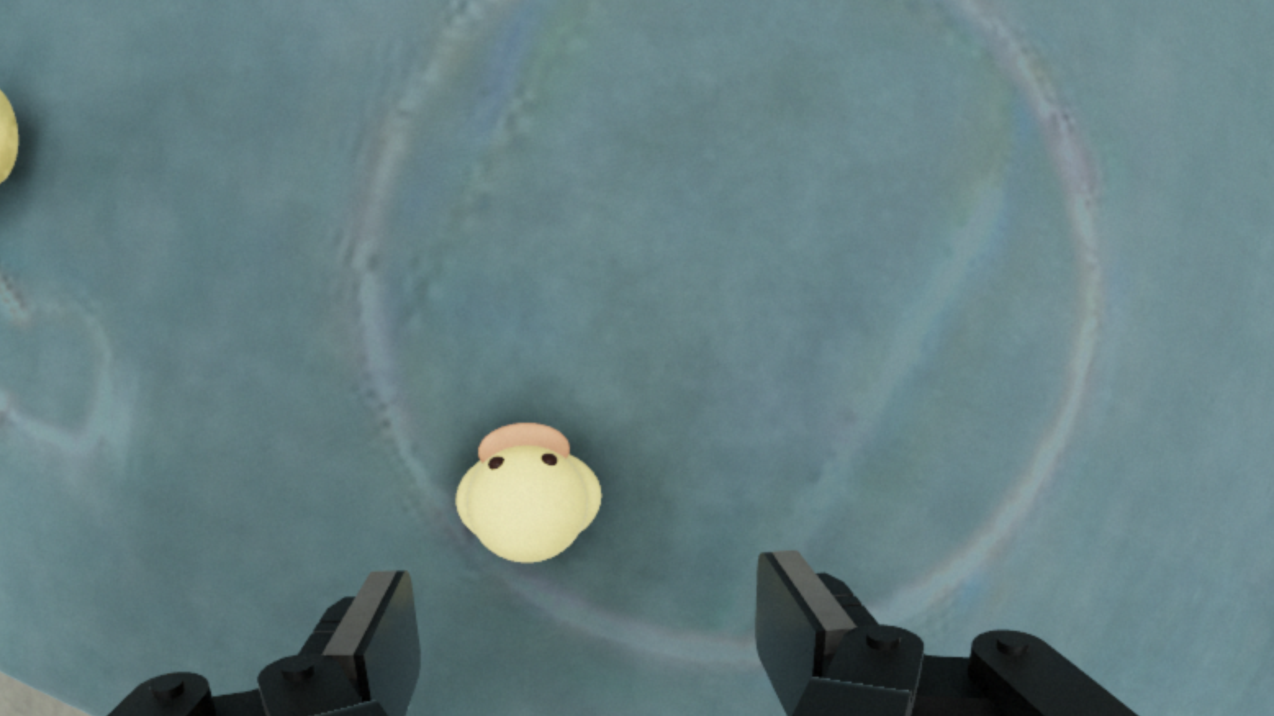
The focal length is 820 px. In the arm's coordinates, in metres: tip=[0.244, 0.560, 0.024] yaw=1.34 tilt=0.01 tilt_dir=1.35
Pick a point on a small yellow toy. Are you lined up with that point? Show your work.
Small yellow toy: pixel (511, 477)
Spot straight below the gripper: (579, 529)
Gap right in the picture ~ -0.016 m
Gap up in the picture ~ 0.015 m
Picture right, in the arm's axes = (cos(yaw), sin(yaw)) = (cos(1.34), sin(1.34)) = (0.229, 0.973)
Picture up, in the arm's axes = (-sin(yaw), cos(yaw)) = (-0.973, 0.229)
Move = gap right * picture right + gap up * picture up = -0.016 * (0.229, 0.973) + 0.015 * (-0.973, 0.229) = (-0.018, -0.012) m
Goal = tip + move = (0.244, 0.560) + (-0.018, -0.012) = (0.226, 0.548) m
Distance to move = sqrt((-0.018)**2 + (-0.012)**2) = 0.022 m
Lined up (within 0.02 m)? 0.022 >= 0.02, so no
